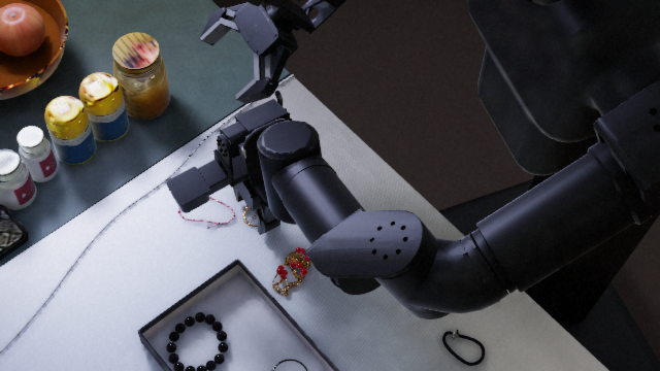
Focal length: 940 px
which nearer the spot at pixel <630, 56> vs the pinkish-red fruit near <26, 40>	The spot at pixel <630, 56>.
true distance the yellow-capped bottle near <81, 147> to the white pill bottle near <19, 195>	0.1m.
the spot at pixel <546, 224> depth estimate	0.9m.
